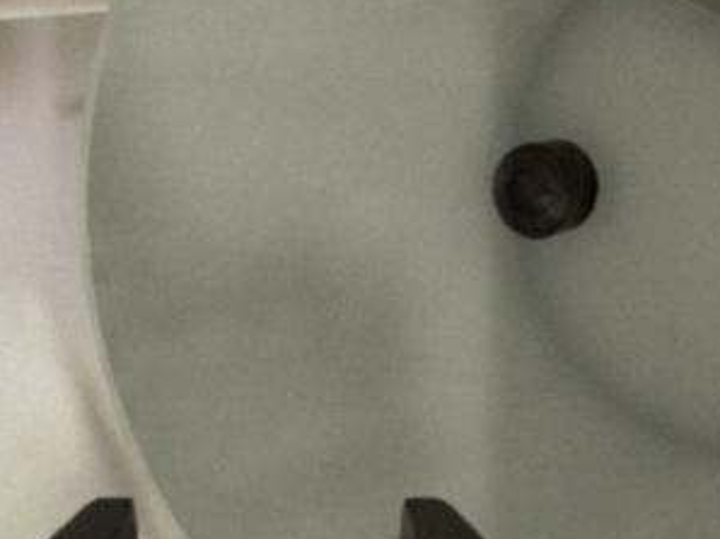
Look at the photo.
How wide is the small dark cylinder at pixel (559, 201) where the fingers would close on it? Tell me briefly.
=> 1.8 centimeters or so.
